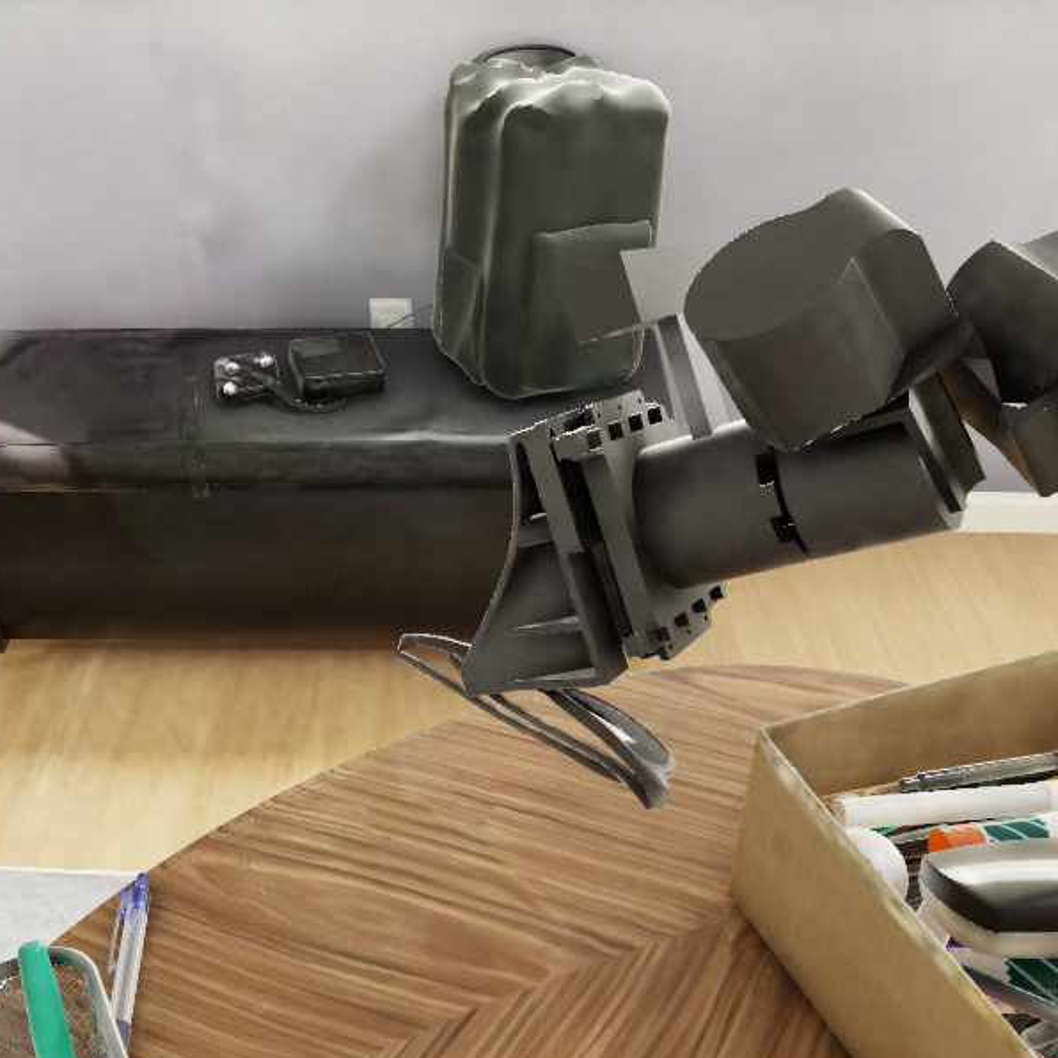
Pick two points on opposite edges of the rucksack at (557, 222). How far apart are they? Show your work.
True size: about 34.6 cm
Opposite edges: (442, 216), (658, 228)
Size in pixels = sqrt((658 - 442)^2 + (228 - 216)^2) = 216 px
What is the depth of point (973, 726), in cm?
62.9
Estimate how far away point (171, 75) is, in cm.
213.3
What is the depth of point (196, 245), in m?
2.31
